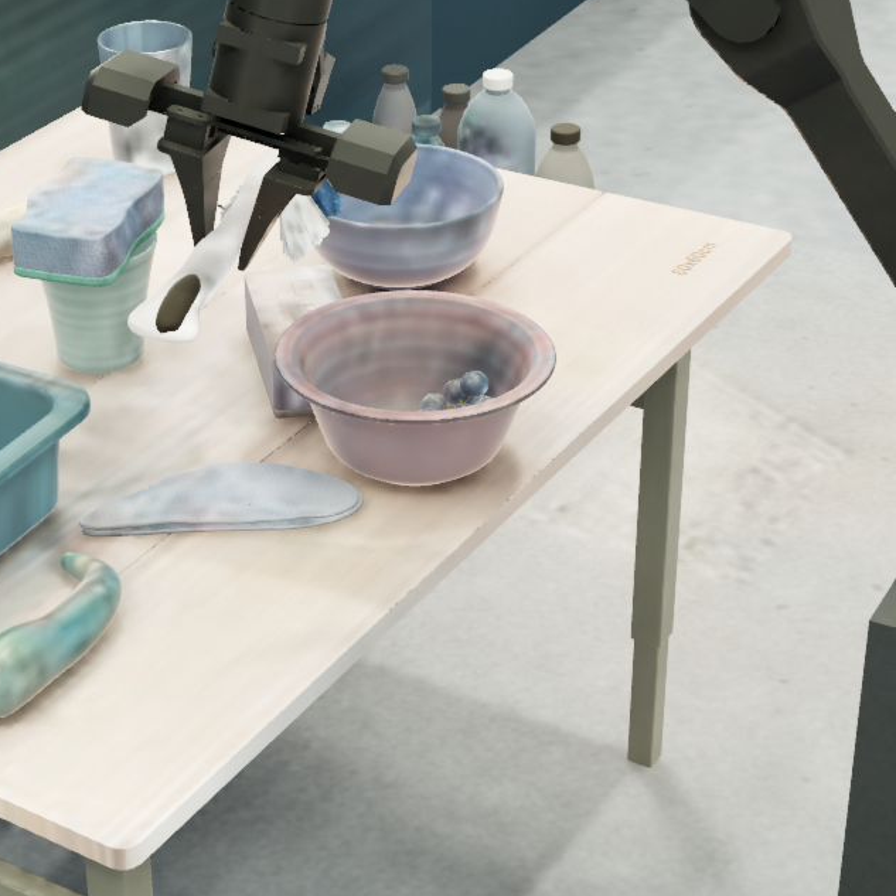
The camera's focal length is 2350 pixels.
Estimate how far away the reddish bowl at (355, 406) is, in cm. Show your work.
Real size ~ 14.4 cm
Edges: (289, 387), (541, 387)
Apparent size = 541 - 289 = 252 px
Depth = focal length * real size / apparent size = 2350 * 14.4 / 252 = 134.3 cm
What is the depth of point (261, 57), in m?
1.29
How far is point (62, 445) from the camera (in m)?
1.45
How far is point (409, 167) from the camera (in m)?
1.33
